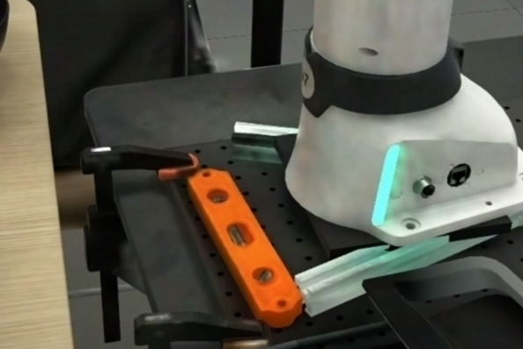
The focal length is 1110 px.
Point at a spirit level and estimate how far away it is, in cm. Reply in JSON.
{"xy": [223, 209], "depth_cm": 95.0}
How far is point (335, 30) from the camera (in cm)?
85.1
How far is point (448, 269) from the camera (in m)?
0.83
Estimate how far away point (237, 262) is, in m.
0.89
